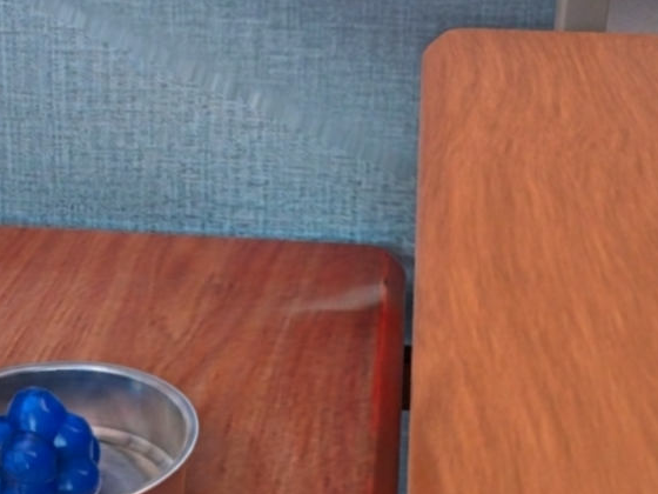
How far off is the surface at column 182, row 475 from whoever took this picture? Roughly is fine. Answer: about 42cm
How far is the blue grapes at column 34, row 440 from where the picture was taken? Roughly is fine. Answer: about 42cm
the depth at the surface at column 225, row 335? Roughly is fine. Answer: about 56cm
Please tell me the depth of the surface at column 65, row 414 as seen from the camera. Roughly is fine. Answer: about 43cm
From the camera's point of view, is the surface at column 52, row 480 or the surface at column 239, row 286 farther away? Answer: the surface at column 239, row 286
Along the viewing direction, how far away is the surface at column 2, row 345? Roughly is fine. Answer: about 55cm
